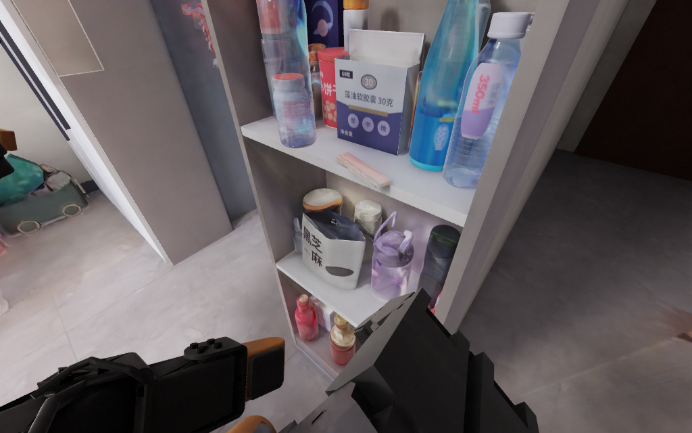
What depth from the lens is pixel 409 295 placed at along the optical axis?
112 mm

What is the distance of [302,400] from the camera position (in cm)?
91.7

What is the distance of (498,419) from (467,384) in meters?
0.013

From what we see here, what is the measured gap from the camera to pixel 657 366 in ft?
3.227

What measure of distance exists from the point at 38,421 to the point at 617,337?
1.577 m

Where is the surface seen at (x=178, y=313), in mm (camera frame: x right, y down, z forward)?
(-729, 421, 1182)

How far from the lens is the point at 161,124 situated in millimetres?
1109

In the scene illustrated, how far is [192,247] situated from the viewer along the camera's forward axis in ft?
4.712

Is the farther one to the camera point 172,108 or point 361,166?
point 172,108

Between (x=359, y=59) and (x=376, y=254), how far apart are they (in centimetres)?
36.8

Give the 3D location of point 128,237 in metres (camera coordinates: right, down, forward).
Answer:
(-1.257, 0.123, 1.570)

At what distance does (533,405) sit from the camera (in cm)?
89.6

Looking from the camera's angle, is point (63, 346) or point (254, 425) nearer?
point (254, 425)

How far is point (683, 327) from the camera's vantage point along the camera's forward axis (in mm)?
1095

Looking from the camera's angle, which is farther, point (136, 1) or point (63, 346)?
point (63, 346)

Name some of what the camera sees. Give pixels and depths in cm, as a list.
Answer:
- white snack bag (322, 244): 63.5 cm
- purple bottle (393, 262): 56.4 cm

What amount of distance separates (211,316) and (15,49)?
1217 mm

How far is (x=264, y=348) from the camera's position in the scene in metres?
0.153
